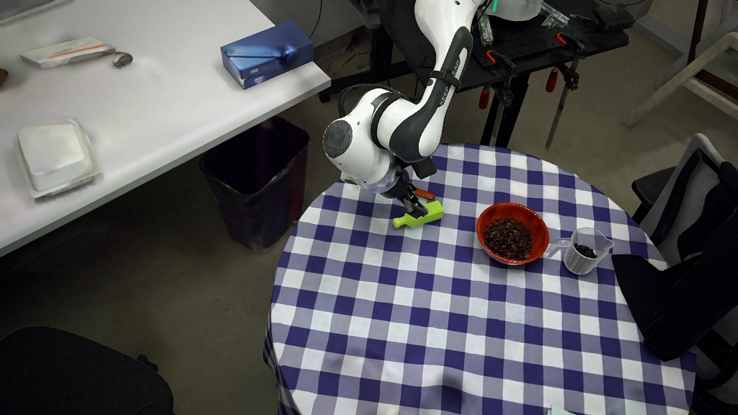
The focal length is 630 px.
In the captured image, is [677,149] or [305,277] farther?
[677,149]

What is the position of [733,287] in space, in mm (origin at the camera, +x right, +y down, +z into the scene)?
(670, 148, 1152)

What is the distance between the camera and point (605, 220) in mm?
1510

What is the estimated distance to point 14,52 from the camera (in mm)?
1737

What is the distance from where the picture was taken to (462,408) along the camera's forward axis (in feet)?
4.027

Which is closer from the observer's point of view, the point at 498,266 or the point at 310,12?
the point at 498,266

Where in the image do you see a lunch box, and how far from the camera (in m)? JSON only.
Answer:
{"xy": [37, 150], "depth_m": 1.432}

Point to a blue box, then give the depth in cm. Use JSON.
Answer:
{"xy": [281, 39], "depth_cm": 172.7}

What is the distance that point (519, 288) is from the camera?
1389 millimetres

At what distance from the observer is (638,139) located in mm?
2706

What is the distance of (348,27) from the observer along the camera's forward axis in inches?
111.63

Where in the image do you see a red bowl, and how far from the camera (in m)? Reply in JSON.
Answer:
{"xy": [526, 213], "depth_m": 1.453}

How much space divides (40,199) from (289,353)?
0.702 m

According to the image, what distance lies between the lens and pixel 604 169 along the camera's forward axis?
2.593m

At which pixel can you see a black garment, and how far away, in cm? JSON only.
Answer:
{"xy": [667, 308], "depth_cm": 122.9}

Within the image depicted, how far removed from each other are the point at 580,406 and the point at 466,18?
78.4cm

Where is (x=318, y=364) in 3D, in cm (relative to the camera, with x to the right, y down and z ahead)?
(-10.1, 31.7, 126.6)

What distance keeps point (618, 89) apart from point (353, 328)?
2122 millimetres

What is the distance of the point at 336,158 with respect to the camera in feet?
3.745

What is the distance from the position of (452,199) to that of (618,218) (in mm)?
402

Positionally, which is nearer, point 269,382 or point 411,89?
point 269,382

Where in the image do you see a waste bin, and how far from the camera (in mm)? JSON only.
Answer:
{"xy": [261, 168], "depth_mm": 2321}
